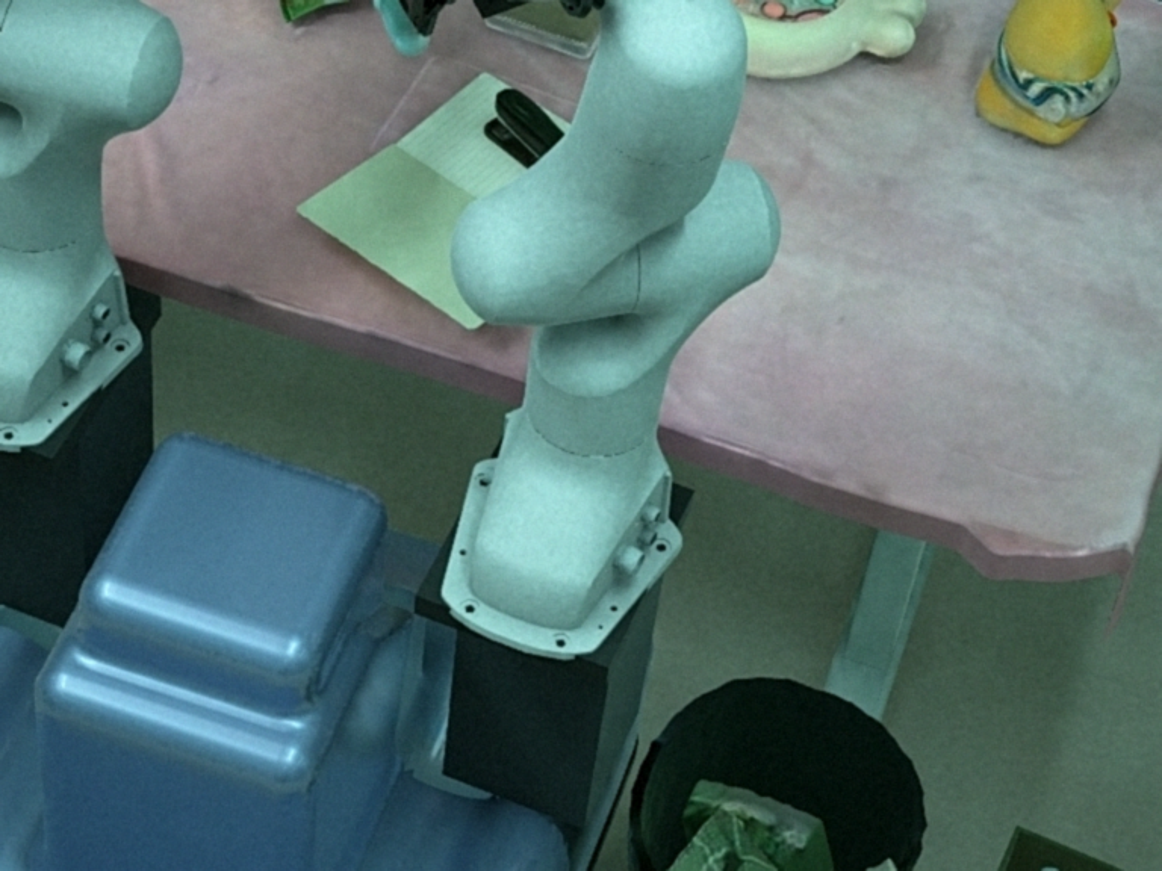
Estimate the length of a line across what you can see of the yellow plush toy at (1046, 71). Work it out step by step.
Real size ≈ 12.5 cm
Endpoints: (985, 71), (1119, 71)
Apparent size = 1119 - 985 = 134 px
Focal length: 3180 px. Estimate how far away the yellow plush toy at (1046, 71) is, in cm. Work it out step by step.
Depth = focal length * real size / apparent size = 3180 * 12.5 / 134 = 296.6 cm
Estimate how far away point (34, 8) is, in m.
2.446
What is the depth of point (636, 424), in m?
2.514
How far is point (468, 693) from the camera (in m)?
2.800
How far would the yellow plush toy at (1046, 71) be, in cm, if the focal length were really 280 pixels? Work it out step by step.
Depth = focal length * real size / apparent size = 280 * 12.5 / 134 = 26.1 cm
